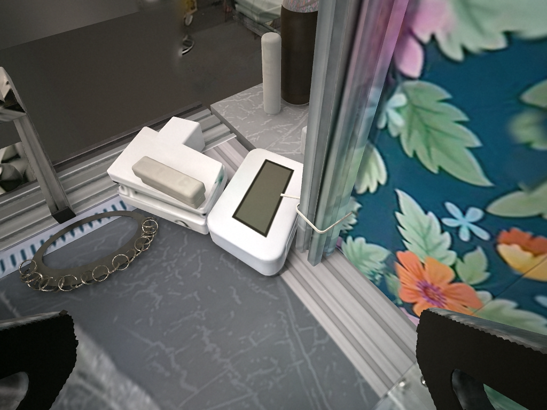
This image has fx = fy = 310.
Relative to the camera, is the spot at (476,10) nearer than the key holder near (120,257)? Return a boolean. true
Camera-to-beige elongated block near (194,191) range? I need it in metres. About 0.327 m.
Identify whichever of the spot at (37,391) and the spot at (367,333) lies farther from the camera. I think the spot at (367,333).
Give me the range from the camera to the spot at (62,278). I need it in metres. Roughly 0.336 m.
